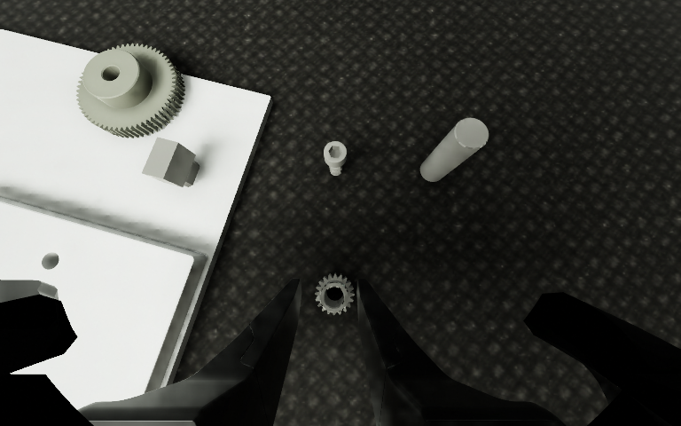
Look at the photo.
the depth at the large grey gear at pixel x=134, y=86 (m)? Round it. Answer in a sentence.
In this image, the depth of the large grey gear at pixel x=134, y=86 is roughly 0.14 meters.
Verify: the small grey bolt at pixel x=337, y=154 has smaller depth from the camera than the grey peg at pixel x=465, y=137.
no
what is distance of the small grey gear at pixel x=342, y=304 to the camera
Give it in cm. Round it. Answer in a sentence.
The small grey gear at pixel x=342, y=304 sits 12 centimeters from the camera.
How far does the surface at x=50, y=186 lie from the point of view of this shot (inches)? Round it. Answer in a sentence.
The camera is separated from the surface at x=50, y=186 by 6 inches.
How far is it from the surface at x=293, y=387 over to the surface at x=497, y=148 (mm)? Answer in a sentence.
distance from the surface at x=293, y=387 to the surface at x=497, y=148 is roughly 198 millimeters
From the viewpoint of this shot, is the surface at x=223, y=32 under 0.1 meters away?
no
